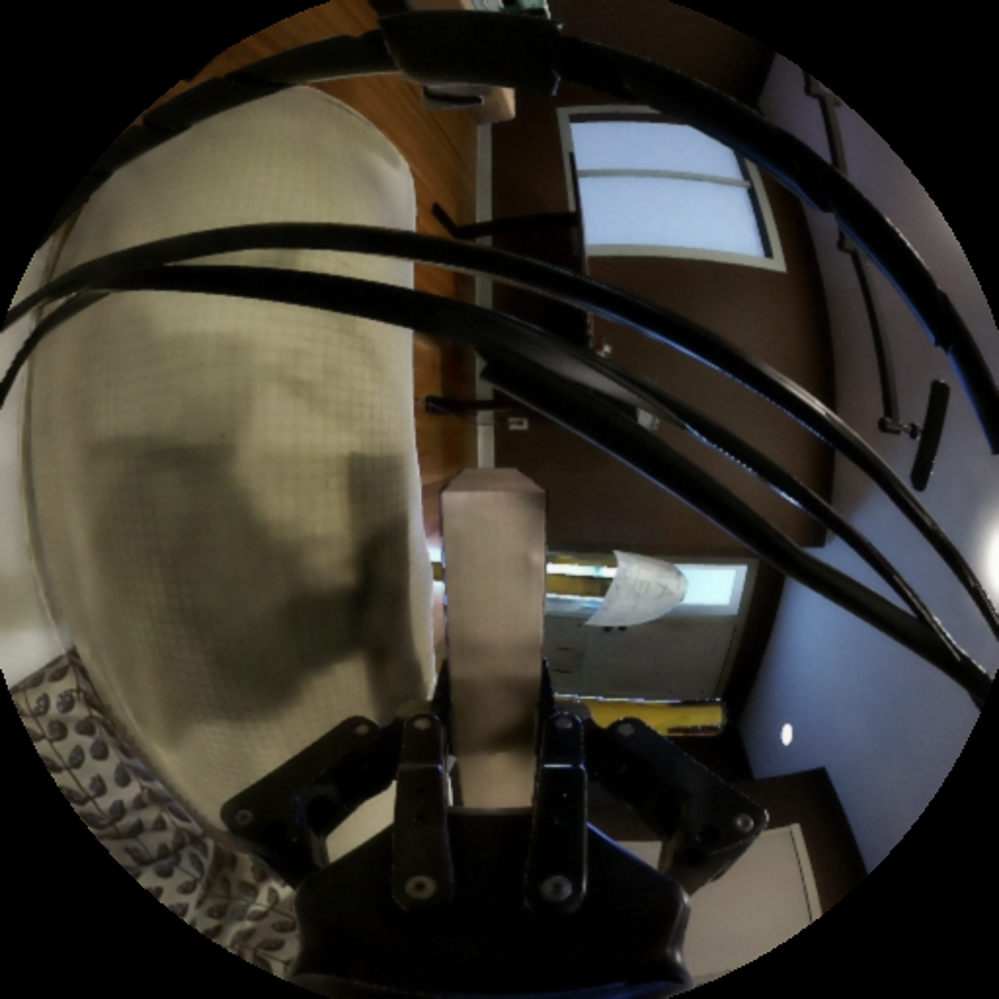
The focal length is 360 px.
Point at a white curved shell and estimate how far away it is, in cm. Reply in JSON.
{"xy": [642, 580], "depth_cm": 88.1}
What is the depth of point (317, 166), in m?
0.112
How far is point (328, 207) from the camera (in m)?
0.122
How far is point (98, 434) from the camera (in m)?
0.087
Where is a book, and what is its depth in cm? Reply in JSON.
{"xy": [494, 557], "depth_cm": 10.2}
